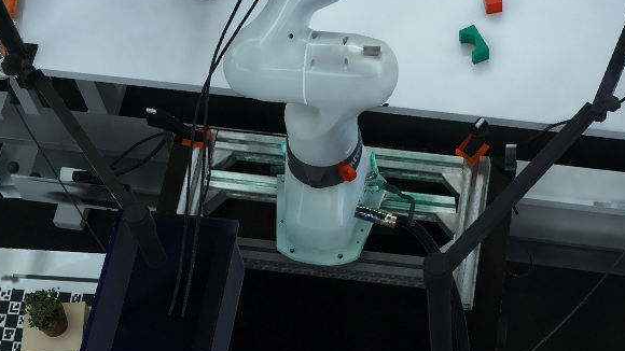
distance camera to the potted plant near (x=54, y=322): 213 cm
farther from lens, point (x=190, y=97) or point (x=399, y=31): point (x=190, y=97)
depth reading for the green arch block near (x=482, y=47): 236 cm
depth to point (x=331, y=196): 213 cm
distance point (x=399, y=31) to the potted plant near (x=54, y=322): 80 cm
sensor-to-point (x=110, y=209) distance: 268 cm
